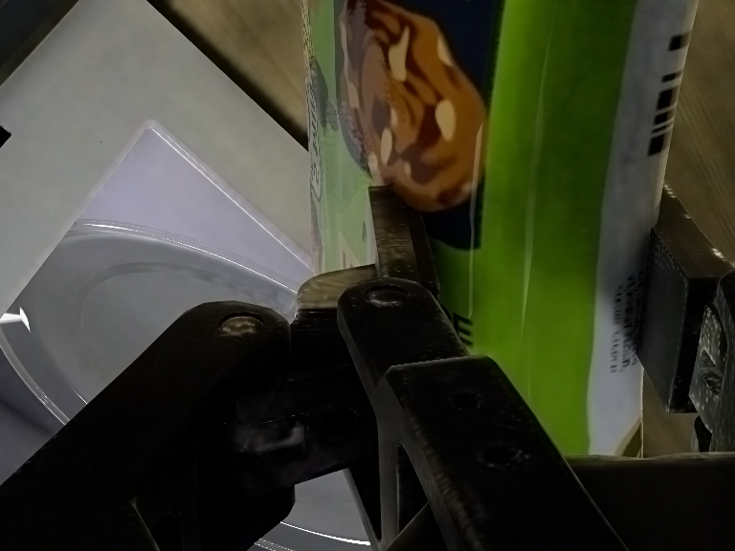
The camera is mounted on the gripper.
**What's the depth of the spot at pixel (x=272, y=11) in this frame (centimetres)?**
I'd estimate 32 centimetres.

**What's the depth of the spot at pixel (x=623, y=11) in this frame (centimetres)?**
I'd estimate 13 centimetres.

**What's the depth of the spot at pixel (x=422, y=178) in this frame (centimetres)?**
I'd estimate 15 centimetres.

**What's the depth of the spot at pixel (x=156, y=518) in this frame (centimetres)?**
I'd estimate 10 centimetres.

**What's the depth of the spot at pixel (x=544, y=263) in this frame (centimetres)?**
I'd estimate 14 centimetres.

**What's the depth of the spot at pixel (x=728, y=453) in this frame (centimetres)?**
I'd estimate 10 centimetres.

